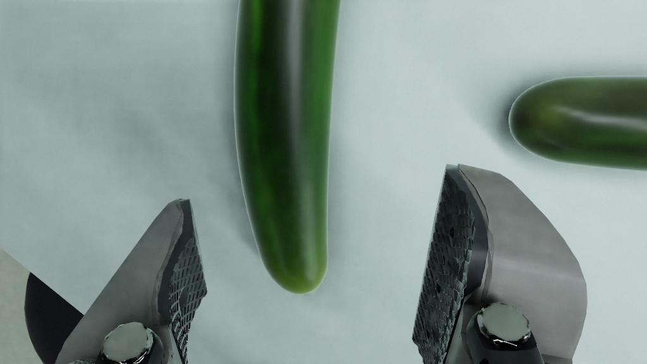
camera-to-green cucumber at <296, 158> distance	17.6cm
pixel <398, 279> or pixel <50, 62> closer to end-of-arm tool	pixel <398, 279>
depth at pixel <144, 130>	21.7cm
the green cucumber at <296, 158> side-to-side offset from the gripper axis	0.7cm to the left
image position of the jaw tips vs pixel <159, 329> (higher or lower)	higher
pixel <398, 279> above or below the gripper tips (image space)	below
